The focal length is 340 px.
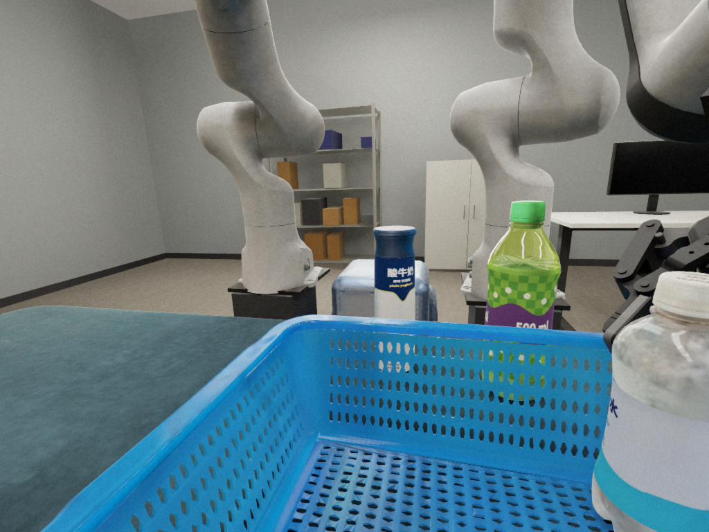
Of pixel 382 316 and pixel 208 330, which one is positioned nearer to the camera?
pixel 382 316

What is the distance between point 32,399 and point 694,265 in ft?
2.000

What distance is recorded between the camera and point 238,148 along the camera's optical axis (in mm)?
669

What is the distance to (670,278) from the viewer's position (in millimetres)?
180

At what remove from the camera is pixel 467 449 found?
0.283 m

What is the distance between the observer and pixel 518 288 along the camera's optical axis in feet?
1.057

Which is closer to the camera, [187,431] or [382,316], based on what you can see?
[187,431]

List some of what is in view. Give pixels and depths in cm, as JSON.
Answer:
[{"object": "green bottle", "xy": [528, 263], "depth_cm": 31.5}, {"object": "blue basket", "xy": [309, 344], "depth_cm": 31.2}]

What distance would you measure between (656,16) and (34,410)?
738 mm

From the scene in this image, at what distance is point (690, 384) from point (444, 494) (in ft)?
0.552

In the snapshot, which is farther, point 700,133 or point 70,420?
point 70,420

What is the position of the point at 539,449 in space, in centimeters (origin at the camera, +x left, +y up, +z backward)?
(-14.6, -14.4, -27.0)

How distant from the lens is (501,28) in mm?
534

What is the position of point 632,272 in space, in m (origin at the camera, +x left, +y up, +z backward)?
(-0.188, -0.004, -0.232)

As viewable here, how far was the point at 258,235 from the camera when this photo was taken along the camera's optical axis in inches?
27.95

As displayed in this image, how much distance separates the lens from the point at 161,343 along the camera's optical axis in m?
0.509

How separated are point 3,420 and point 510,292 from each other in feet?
1.713

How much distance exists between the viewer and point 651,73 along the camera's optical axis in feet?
1.020
